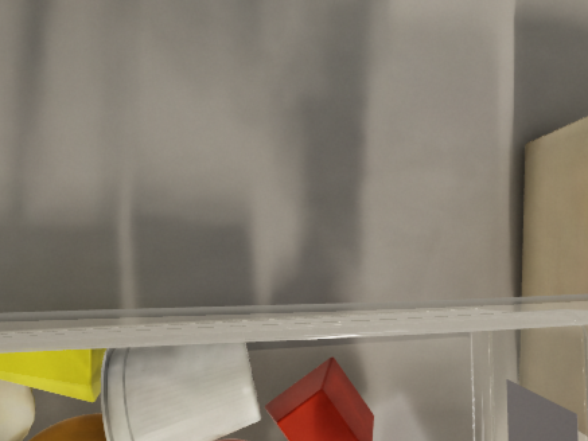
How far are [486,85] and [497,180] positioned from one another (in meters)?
0.05

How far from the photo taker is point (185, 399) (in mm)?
142

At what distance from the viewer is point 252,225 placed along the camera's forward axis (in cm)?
19.5

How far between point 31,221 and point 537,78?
0.25 m

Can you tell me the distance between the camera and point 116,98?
0.655 feet

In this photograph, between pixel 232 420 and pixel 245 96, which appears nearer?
pixel 232 420

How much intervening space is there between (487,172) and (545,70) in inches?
2.62

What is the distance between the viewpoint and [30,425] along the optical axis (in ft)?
0.59

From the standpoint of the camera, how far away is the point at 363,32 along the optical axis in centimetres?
20.1

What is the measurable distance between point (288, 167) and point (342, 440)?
0.396 feet

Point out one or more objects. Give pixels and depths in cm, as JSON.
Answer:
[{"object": "red block", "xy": [330, 397], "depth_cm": 15.4}]

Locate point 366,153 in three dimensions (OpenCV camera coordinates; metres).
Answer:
(0.038, -0.032, 0.197)

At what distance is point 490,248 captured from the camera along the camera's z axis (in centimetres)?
19.2

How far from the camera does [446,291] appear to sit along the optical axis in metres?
0.19

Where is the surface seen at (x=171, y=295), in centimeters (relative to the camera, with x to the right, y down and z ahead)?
(-5.2, 3.4, 19.3)

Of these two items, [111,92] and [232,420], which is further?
[111,92]

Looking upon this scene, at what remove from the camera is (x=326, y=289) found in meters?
0.19

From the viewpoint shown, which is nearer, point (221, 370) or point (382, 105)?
point (221, 370)
